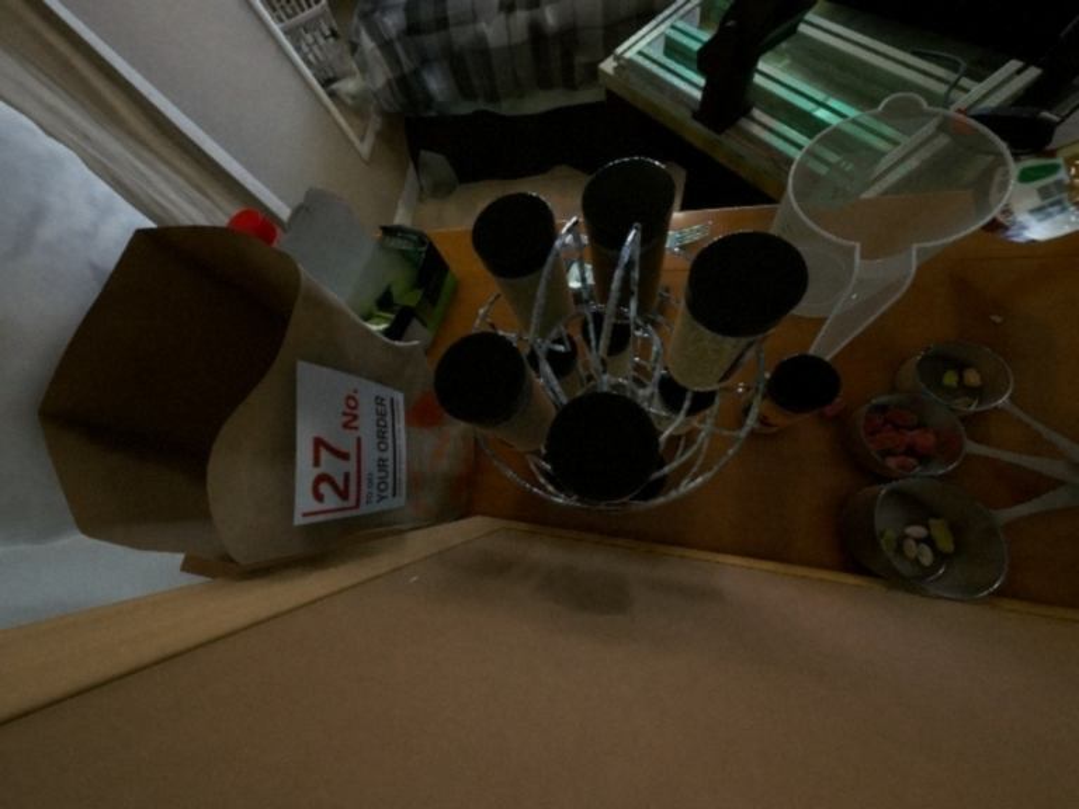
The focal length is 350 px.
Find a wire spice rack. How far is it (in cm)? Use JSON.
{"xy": [610, 309], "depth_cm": 12.3}
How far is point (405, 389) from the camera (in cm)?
26.1
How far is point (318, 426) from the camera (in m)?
0.152
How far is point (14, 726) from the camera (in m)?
0.062
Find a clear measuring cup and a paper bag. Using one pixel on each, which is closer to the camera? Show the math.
Clear measuring cup: pixel (860, 172), depth ~ 31.3 cm
Paper bag: pixel (243, 458), depth ~ 13.8 cm
Depths: 13.8 < 31.3
Answer: paper bag
